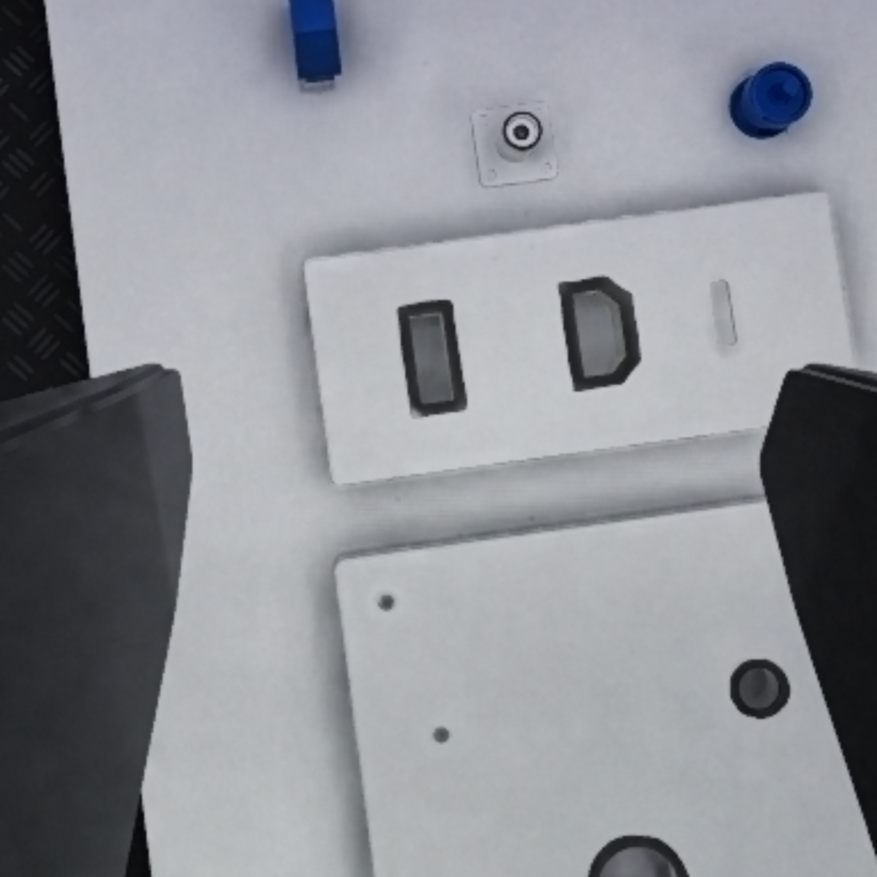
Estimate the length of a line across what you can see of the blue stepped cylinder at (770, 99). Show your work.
True size: about 1.9 cm
Endpoints: (736, 125), (805, 73)
Size in the image = sqrt((805 - 736)^2 + (125 - 73)^2) = 86 px
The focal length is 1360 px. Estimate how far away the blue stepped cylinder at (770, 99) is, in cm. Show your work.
Distance = focal length * true size / size in the image = 1360 * 1.9 / 86 = 30.0 cm
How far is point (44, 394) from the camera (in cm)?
7.7
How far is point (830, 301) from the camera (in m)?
0.296
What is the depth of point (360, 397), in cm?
29.3
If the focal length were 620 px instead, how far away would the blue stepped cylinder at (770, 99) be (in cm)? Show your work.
Distance = focal length * true size / size in the image = 620 * 1.9 / 86 = 13.7 cm
